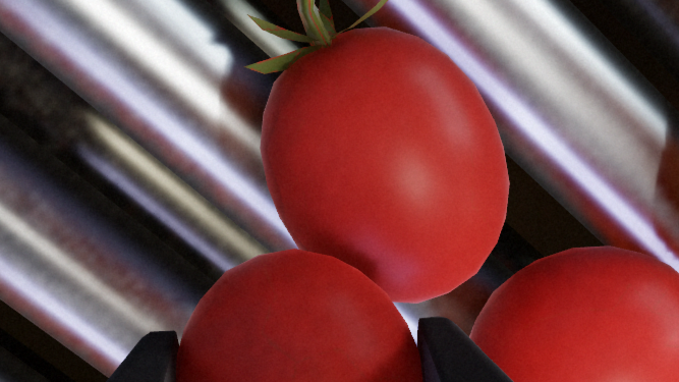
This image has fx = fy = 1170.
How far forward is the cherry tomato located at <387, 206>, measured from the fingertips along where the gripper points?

1.2 cm

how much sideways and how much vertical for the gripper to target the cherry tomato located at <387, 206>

Right: 0.9 cm, up: 1.1 cm

